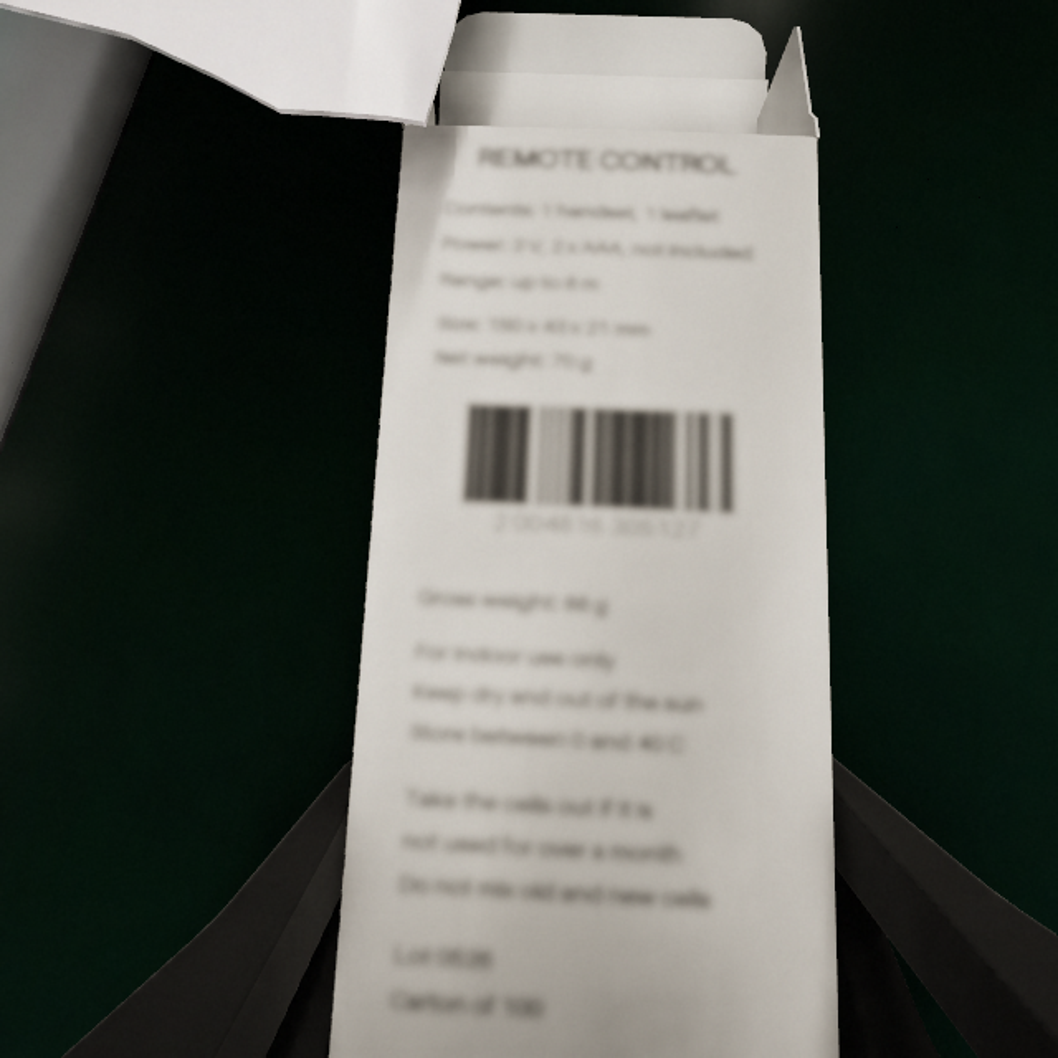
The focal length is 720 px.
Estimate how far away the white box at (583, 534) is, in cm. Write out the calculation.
Physical size ≈ 6.0 cm
Endpoints: (370, 534), (826, 534)
Apparent size = 826 − 370 = 456 px
Depth = focal length × physical size ÷ apparent size = 720 × 6.0 ÷ 456 = 9.5 cm
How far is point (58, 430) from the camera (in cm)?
12.9
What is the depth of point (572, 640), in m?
0.092
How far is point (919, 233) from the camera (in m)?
0.133
